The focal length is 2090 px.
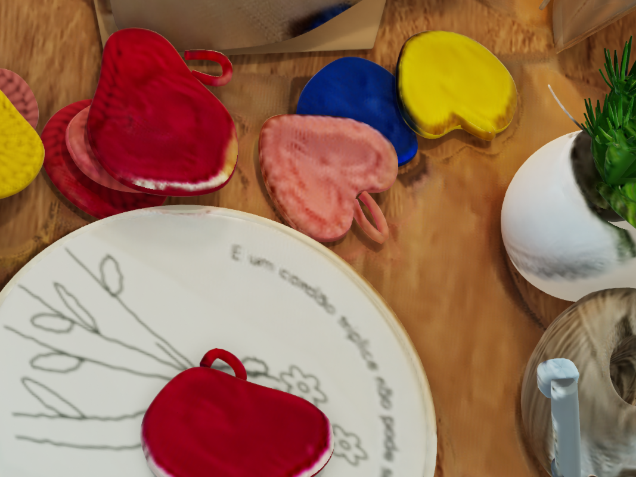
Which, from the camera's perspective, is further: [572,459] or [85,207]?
[85,207]

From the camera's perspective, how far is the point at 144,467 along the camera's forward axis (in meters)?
0.66

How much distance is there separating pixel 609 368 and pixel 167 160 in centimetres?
17.2

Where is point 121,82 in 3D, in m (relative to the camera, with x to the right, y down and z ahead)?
(-0.067, -0.053, 0.717)

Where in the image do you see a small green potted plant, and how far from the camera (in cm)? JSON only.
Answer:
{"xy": [631, 201], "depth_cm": 71.6}

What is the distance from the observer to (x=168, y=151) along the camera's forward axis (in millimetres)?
709

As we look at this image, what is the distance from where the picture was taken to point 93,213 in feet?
2.32

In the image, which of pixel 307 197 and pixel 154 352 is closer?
pixel 154 352

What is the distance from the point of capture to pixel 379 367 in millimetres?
709

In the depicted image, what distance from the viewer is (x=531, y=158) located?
2.481 feet

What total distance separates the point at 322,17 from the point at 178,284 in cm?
12.7

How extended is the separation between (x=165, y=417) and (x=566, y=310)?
154 millimetres

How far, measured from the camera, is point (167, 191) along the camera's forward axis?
2.304 feet

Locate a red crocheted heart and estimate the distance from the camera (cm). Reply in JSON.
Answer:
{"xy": [185, 415], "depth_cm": 66.8}

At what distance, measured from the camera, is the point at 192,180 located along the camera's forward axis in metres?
0.71

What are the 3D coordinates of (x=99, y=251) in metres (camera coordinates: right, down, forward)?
(-0.073, 0.004, 0.693)

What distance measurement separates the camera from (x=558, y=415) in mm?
479

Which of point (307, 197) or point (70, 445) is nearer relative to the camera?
point (70, 445)

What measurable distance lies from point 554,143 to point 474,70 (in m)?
0.05

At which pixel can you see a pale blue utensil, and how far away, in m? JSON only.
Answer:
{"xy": [561, 376], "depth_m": 0.467}
